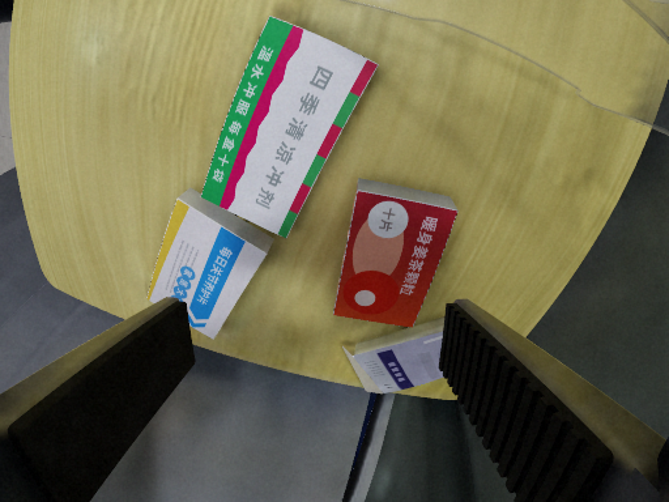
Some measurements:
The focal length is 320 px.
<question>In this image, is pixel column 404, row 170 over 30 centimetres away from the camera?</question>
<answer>no</answer>
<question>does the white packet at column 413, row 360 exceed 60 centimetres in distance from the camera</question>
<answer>no</answer>
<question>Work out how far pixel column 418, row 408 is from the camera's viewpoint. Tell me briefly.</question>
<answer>It's about 39.4 centimetres away.</answer>
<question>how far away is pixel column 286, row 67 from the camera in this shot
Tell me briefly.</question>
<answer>16.2 centimetres, roughly.</answer>
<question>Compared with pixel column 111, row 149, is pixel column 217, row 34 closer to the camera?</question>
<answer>yes</answer>
